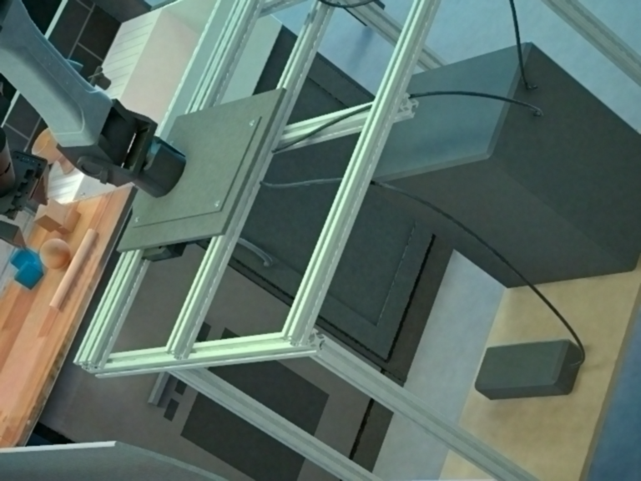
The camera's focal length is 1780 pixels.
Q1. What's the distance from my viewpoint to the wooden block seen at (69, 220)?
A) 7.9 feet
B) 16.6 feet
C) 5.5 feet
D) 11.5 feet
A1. A

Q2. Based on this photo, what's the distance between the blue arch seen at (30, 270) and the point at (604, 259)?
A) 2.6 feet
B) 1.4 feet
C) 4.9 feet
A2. A

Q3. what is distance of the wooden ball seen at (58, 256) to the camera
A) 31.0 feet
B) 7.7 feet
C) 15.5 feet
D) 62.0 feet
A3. B

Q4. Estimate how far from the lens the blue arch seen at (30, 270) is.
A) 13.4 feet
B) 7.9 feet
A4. B

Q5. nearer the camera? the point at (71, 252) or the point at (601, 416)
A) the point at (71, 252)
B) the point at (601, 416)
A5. B

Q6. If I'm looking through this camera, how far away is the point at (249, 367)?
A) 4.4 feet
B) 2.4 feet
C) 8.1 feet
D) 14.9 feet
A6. C

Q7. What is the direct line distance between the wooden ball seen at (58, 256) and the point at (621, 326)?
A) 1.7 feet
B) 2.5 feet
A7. B

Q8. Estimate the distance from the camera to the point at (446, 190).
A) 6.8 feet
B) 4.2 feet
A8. A

